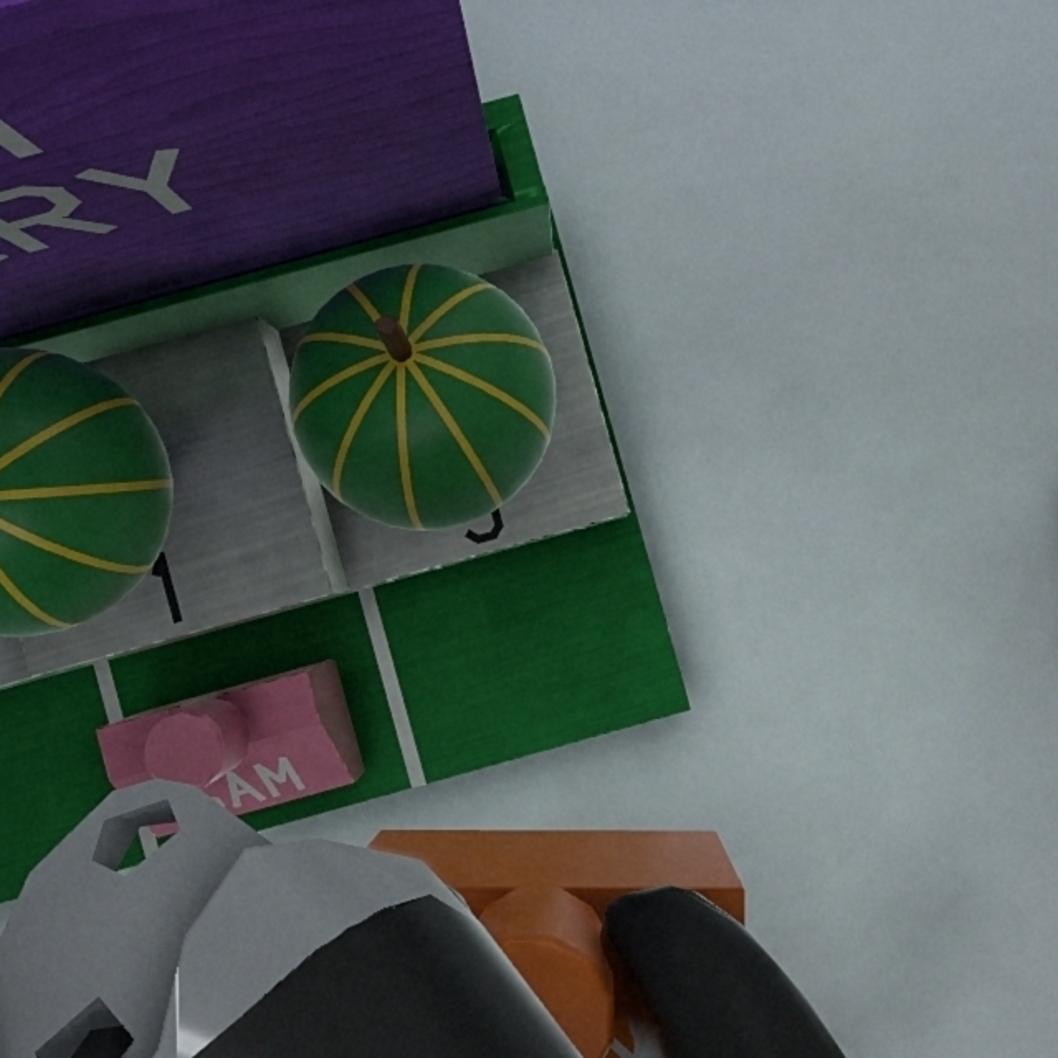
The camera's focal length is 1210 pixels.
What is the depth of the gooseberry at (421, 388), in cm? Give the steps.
Physical span ≈ 3.8 cm
Opposite edges: (421, 264), (421, 530)
Apparent span = 530 - 264 = 266 px
Distance = focal length · physical span / apparent span = 1210 · 3.8 / 266 = 17.3 cm
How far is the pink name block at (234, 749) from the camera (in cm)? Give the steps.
Physical span ≈ 4.5 cm
Opposite edges: (112, 784), (350, 718)
Apparent span = √((350 - 112)² + (784 - 718)²) = 247 px
Distance = focal length · physical span / apparent span = 1210 · 4.5 / 247 = 22.0 cm
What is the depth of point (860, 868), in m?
0.260
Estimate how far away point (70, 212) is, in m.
0.158
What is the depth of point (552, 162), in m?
0.262
